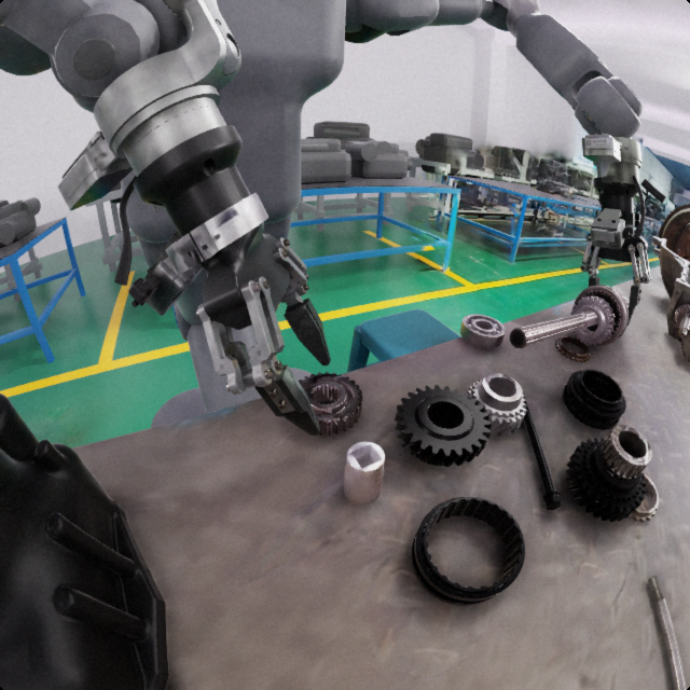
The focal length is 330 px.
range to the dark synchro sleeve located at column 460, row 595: 130 mm
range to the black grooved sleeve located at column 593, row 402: 236 mm
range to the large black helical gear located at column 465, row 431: 209 mm
